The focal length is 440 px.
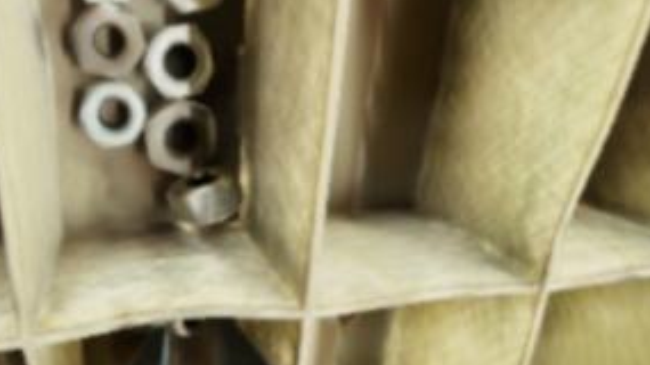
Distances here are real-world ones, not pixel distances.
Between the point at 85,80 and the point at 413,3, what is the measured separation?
0.069m

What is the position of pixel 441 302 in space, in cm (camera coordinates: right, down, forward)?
(2.3, 2.9, 11.5)

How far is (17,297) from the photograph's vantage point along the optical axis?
5.0cm

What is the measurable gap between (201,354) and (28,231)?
68 mm

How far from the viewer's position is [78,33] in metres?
0.069

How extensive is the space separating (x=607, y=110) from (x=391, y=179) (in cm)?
4.3

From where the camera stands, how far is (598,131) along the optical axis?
84mm

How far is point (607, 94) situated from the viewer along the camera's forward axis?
8.2 cm

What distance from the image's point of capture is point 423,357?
0.122 m

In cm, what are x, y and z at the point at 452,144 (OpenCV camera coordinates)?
(2.3, -0.7, 11.0)

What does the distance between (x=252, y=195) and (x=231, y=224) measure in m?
0.012

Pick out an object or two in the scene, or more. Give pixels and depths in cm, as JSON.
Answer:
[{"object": "small silver nut", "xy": [197, 69], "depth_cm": 8.0}]

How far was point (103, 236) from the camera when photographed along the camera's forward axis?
0.277 ft

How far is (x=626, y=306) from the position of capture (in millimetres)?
129

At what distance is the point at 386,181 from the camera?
0.379 ft
